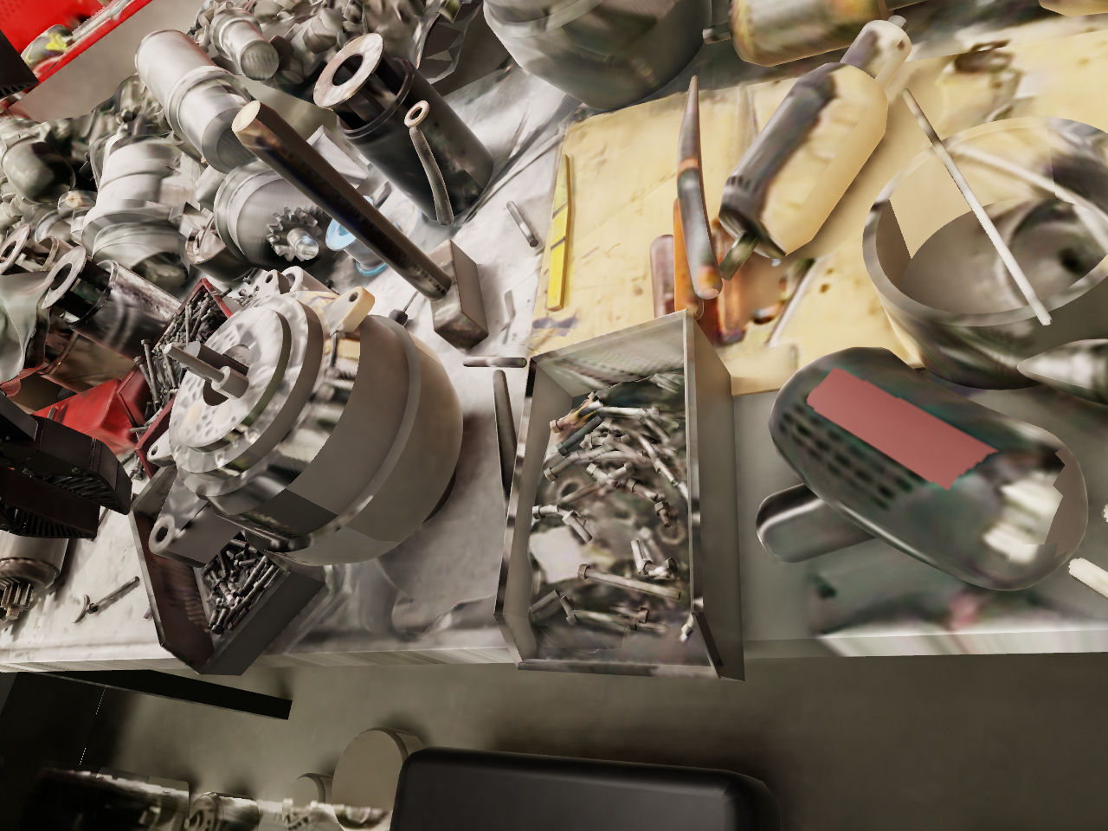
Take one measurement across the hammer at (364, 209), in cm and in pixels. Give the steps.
Actual size: about 21.1 cm
Edge pixels: (253, 101), (488, 329)
Apparent size = sqrt((488 - 253)^2 + (329 - 101)^2) = 327 px
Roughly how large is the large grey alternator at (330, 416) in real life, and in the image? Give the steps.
Actual size: about 16.1 cm
Edge pixels: (169, 419), (462, 415)
Apparent size = sqrt((462 - 169)^2 + (419 - 415)^2) = 293 px
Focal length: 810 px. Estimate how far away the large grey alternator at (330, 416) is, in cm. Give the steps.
Distance = focal length * actual size / apparent size = 810 * 16.1 / 293 = 44.5 cm
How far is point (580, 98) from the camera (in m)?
0.61
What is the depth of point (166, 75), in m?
0.71
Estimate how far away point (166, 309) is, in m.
0.78
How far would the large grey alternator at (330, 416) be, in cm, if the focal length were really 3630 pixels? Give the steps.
Distance = focal length * actual size / apparent size = 3630 * 16.1 / 293 = 199.5 cm
